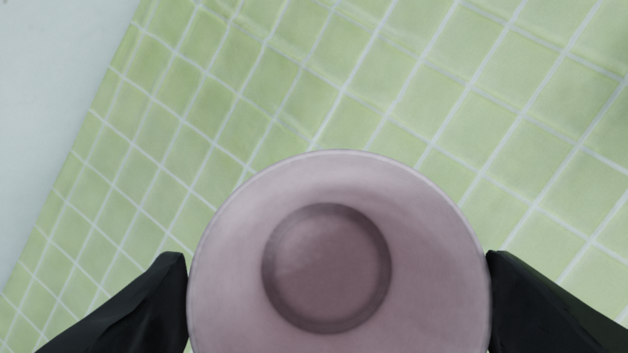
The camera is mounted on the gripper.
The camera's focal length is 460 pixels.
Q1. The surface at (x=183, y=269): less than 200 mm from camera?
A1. Yes.

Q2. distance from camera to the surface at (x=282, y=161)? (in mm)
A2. 115

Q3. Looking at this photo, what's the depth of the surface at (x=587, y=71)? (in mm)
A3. 296

